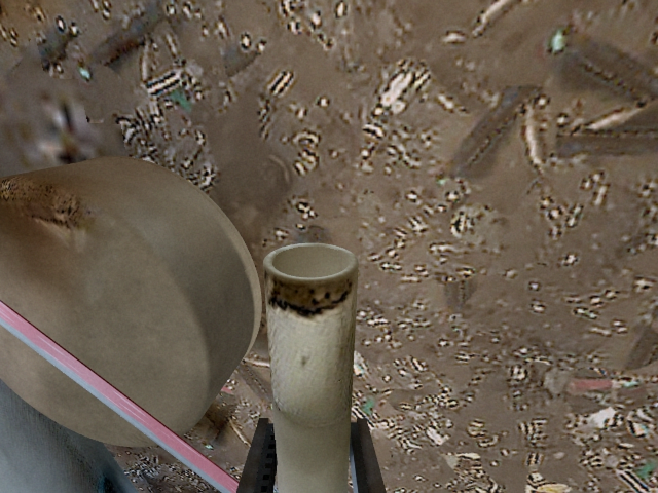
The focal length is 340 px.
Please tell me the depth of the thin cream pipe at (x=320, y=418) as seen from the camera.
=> 102 mm
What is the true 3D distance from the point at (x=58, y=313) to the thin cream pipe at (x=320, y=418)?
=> 160 mm
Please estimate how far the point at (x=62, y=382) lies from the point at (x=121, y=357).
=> 56 mm
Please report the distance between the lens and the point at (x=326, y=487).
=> 114 mm
